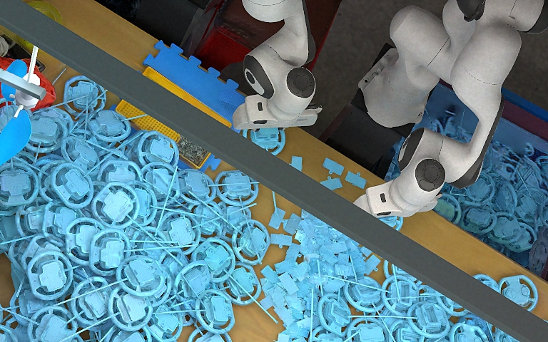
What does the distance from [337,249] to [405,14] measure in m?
0.592

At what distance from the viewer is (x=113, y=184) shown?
2934mm

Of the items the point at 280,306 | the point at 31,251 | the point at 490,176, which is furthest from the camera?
the point at 490,176

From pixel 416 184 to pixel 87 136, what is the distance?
79.4 centimetres

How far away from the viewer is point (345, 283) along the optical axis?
315.1cm

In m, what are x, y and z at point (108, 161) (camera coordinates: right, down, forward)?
(-0.377, -0.022, 2.999)

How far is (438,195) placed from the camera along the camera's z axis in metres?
3.024

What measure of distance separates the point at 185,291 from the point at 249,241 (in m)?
0.215

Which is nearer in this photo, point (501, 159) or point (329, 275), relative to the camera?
point (329, 275)

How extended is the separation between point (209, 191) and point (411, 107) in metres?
0.560

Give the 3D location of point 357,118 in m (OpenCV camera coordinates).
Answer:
(0.215, -0.135, 3.373)

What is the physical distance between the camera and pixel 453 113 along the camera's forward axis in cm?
405.4

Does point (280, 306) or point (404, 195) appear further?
point (280, 306)

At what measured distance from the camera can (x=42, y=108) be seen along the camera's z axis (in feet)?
10.052

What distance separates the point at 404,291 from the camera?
10.365 feet

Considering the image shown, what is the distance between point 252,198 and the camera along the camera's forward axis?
3.150 m

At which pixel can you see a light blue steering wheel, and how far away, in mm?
(245, 191), 3153 mm

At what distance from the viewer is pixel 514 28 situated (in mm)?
2730
